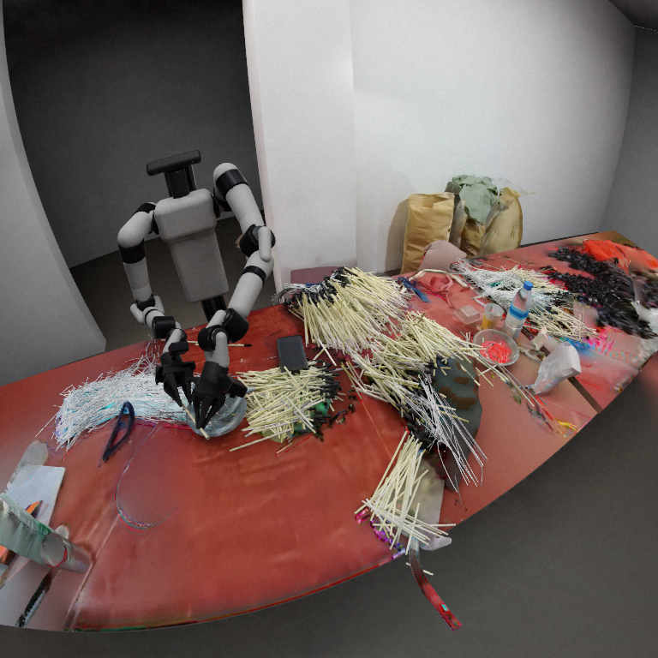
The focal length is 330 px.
**Question:** What's the distance to pixel (91, 403) from the camera position? In mm, please. Just the number.
**Answer:** 835

**Question:** From this vantage point, how far off is pixel (354, 74)? In mm, please. Just the number.
**Answer:** 1495

**Question:** Would you say pixel (380, 519) sits under 1200 mm away from the camera? Answer yes or no.
**Answer:** Yes.

**Question:** For this image, determine the depth of pixel (347, 427). In mm, please. Just the number.
**Answer:** 812

